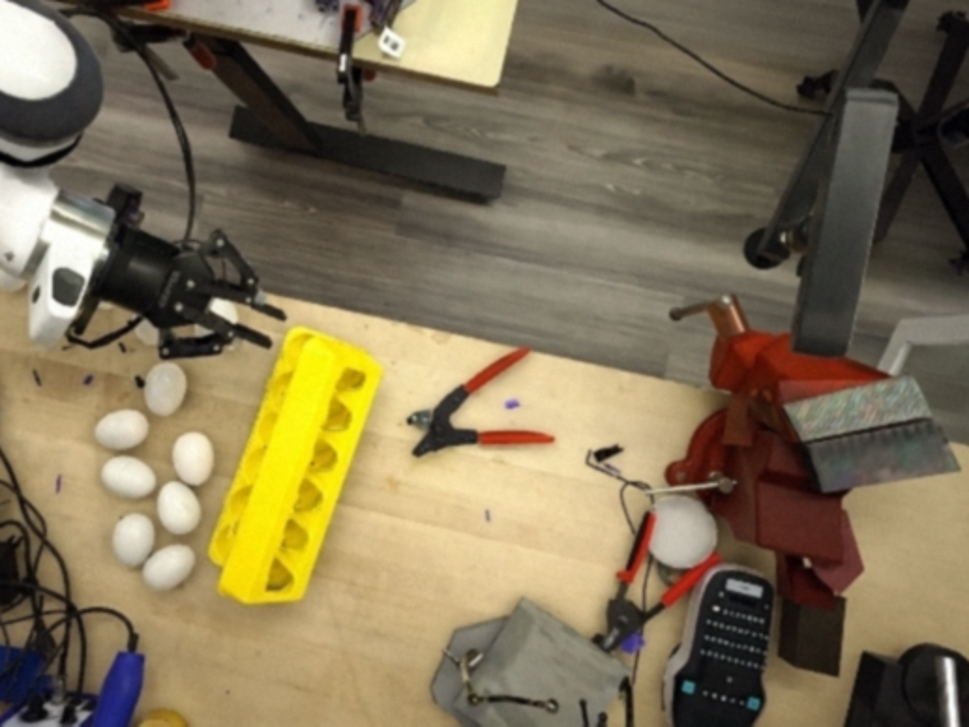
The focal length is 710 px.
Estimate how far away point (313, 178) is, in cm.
180.0
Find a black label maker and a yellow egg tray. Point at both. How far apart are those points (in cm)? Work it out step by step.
Black label maker: pixel (724, 613), depth ≈ 78.4 cm
Yellow egg tray: pixel (298, 514), depth ≈ 79.3 cm
Offset in the image plane ≈ 48.2 cm
Depth offset = 79.3 − 78.4 = 0.9 cm
Total distance = √(offset in the image plane² + depth offset²) = √(48.2² + 0.9²) = 48.2 cm
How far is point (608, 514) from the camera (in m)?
0.837
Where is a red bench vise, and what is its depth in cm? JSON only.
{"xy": [767, 448], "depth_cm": 69.4}
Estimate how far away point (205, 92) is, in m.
1.816
